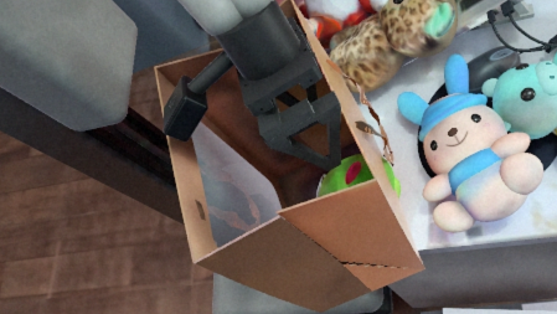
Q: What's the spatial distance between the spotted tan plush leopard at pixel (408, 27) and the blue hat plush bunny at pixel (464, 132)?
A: 155 mm
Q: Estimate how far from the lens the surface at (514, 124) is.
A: 575 mm
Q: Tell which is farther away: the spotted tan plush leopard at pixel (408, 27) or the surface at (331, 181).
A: the spotted tan plush leopard at pixel (408, 27)
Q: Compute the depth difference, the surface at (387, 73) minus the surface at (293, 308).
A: -561 mm
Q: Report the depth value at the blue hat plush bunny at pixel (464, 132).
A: 572 mm
